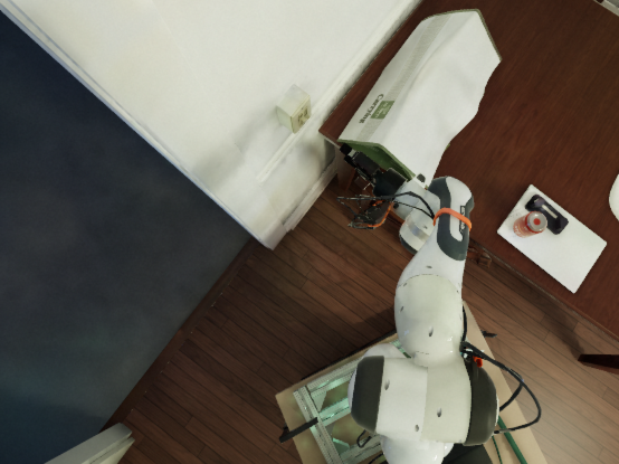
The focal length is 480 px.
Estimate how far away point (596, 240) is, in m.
1.50
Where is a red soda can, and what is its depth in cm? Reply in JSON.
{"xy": [522, 224], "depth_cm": 141.0}
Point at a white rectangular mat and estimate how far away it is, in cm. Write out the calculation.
Pixel: (578, 255)
Edges: (512, 208), (591, 269)
Size in the image = sqrt((591 - 512)^2 + (269 - 208)^2) = 100 px
Physical size: about 30.2 cm
Distance = focal length * physical size / size in the image = 480 * 30.2 / 100 = 145.0 cm
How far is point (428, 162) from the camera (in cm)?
147.0
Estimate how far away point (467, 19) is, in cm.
144.1
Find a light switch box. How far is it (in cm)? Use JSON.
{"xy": [287, 105], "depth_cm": 110.8}
